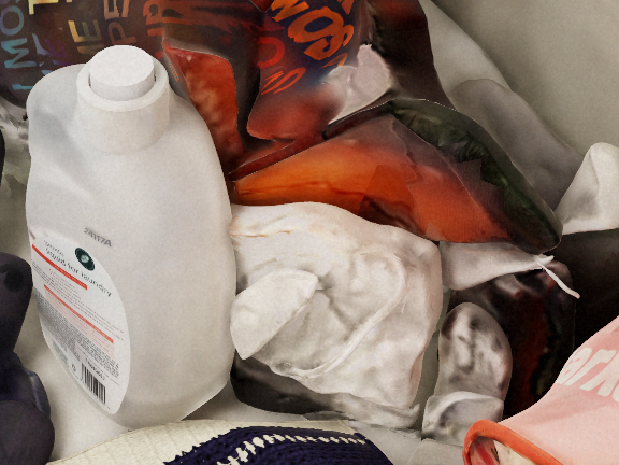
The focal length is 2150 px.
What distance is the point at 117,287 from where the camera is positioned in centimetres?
140.2

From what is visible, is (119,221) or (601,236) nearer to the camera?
(119,221)

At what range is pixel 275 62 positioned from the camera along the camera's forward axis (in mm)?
1494

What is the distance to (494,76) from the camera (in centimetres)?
164.5

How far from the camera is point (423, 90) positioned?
1.422m

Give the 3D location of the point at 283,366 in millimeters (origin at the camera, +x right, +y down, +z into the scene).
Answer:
(-18, 91, 1463)

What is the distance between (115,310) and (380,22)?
26.2 cm

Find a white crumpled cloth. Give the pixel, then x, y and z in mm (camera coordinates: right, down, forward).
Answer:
(334, 290), at (17, 39, 1454)

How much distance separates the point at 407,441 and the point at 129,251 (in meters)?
0.263

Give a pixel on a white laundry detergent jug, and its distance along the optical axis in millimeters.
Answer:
(163, 183), 1376 millimeters

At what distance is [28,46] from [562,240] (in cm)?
40.8

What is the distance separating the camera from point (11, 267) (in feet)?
4.939

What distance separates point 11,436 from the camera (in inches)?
57.65

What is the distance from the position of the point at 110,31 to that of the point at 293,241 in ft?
0.678

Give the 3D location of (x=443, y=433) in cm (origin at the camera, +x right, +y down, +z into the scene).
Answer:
(9.2, 13.8, 148.4)

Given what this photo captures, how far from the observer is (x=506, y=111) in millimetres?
1583

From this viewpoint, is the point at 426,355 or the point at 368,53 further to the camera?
the point at 426,355

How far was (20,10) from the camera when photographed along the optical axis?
1548mm

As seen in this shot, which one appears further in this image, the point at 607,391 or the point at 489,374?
the point at 489,374
